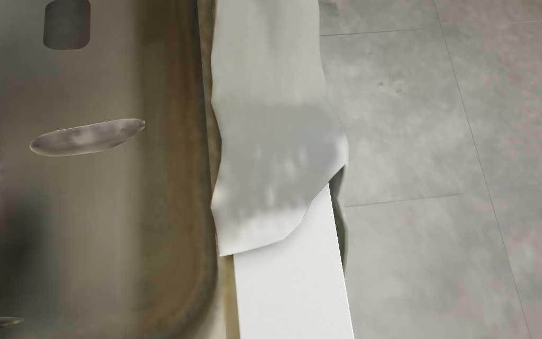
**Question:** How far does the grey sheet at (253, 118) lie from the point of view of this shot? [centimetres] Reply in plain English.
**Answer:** Looking through the camera, the grey sheet at (253, 118) is about 20cm away.

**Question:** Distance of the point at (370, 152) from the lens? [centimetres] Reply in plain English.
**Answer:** In this image, the depth of the point at (370, 152) is roughly 112cm.

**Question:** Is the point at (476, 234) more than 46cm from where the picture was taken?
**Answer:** yes

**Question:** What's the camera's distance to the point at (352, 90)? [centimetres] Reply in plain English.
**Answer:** Looking through the camera, the point at (352, 90) is about 118cm away.

